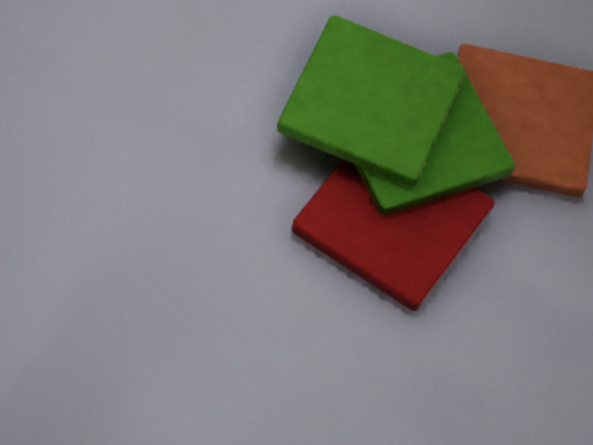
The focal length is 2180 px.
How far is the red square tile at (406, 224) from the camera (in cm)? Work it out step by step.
Actual size ≈ 2.6 cm
Opposite edges: (330, 175), (456, 257)
Size in the image = √((456 − 330)² + (257 − 175)²) = 150 px
Distance from the camera = focal length × actual size / size in the image = 2180 × 2.6 / 150 = 37.8 cm
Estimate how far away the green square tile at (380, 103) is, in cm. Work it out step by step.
Actual size ≈ 2.6 cm
Opposite edges: (302, 71), (441, 128)
Size in the image = √((441 − 302)² + (128 − 71)²) = 150 px
Distance from the camera = focal length × actual size / size in the image = 2180 × 2.6 / 150 = 37.8 cm
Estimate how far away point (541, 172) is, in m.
0.38
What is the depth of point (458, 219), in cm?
37.2
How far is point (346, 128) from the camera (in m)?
0.37
